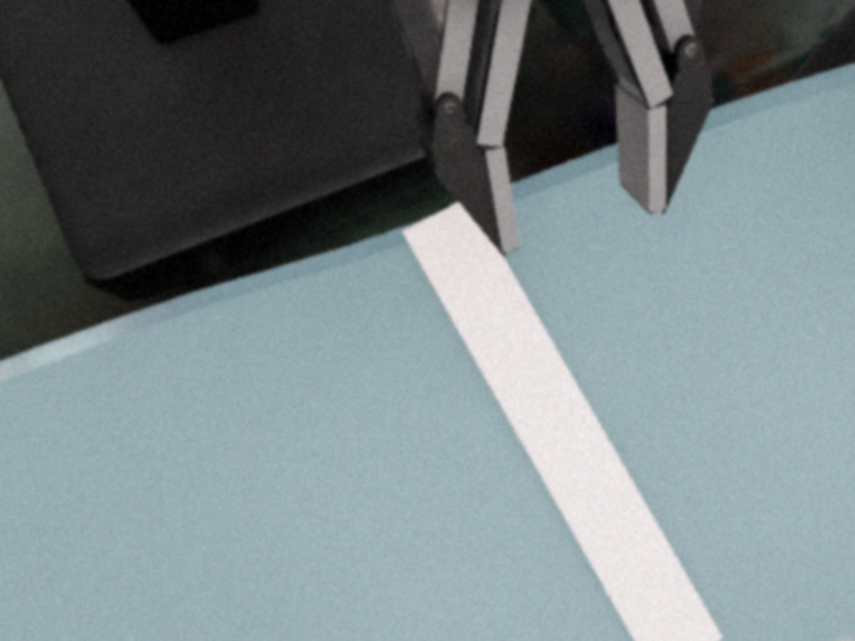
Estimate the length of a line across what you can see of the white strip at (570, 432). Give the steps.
Actual size ≈ 3.5 cm
Endpoints: (529, 456), (596, 418)
Apparent size = sqrt((596 - 529)^2 + (456 - 418)^2) = 77 px
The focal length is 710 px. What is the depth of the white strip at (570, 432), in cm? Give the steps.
Distance = focal length * actual size / apparent size = 710 * 3.5 / 77 = 32.3 cm
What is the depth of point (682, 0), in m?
0.207
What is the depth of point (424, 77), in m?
0.202
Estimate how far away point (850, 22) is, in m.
0.845
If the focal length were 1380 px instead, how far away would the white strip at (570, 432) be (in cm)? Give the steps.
Distance = focal length * actual size / apparent size = 1380 * 3.5 / 77 = 62.7 cm
